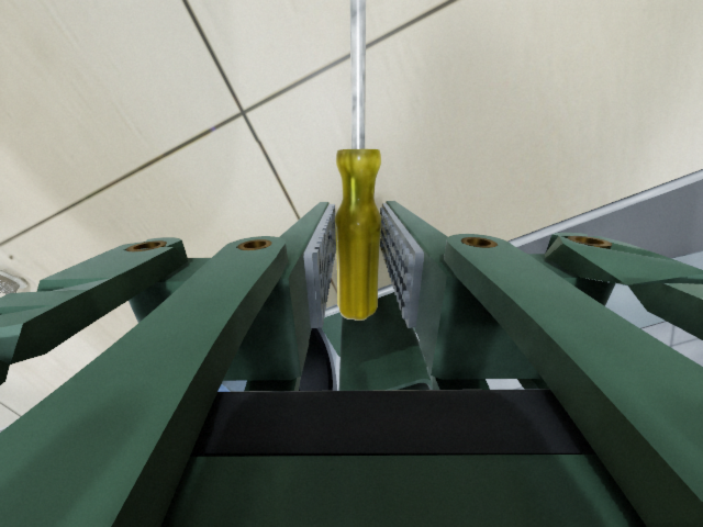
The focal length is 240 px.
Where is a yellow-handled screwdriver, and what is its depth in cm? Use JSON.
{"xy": [352, 245], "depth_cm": 10.9}
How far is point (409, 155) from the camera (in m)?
0.17
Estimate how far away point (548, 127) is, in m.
0.17
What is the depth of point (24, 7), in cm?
13.9
